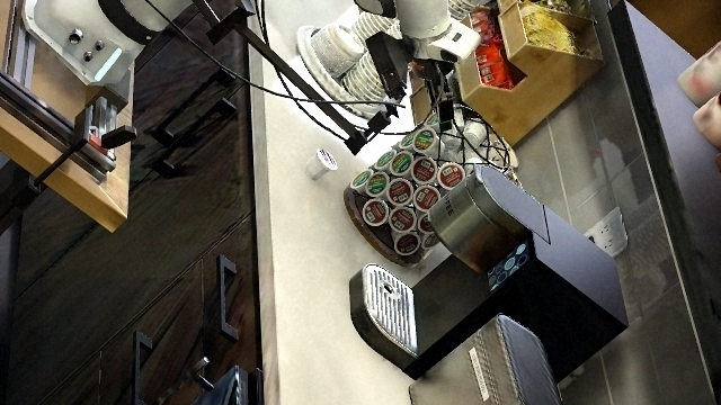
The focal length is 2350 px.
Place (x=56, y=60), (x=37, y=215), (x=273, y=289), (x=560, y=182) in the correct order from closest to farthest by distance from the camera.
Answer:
1. (x=273, y=289)
2. (x=56, y=60)
3. (x=560, y=182)
4. (x=37, y=215)

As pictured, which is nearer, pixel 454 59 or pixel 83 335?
pixel 454 59

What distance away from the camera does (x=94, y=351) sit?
4376 millimetres

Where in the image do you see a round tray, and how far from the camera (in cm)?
(305, 53), 461.7 cm

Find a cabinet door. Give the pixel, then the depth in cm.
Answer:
[165, 218], 447.0 cm

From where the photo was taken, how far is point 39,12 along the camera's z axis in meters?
4.089

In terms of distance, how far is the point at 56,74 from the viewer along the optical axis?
13.648 feet

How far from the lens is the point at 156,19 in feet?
13.376

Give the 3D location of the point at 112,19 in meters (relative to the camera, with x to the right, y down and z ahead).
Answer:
(-0.431, -0.318, 4.074)

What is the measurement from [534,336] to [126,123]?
844 mm

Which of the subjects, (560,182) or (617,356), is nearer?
(617,356)

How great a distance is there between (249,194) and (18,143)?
1.660 ft

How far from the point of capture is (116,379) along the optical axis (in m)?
4.233

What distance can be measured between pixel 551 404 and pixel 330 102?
70.4 cm

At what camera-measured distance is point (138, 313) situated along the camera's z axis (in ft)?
14.182

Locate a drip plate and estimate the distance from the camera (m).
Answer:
(389,305), 4.098 m

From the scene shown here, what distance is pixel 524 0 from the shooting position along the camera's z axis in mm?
4845

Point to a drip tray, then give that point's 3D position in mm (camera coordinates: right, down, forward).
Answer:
(404, 359), at (77, 271, 4044)

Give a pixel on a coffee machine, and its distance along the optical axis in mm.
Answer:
(498, 248), 4011 mm

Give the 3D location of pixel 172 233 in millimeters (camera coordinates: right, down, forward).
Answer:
(-352, 58, 4404)

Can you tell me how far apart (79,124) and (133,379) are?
474 mm

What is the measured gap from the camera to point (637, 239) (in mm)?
4306

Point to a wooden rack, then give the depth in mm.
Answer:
(533, 69), 4701 mm
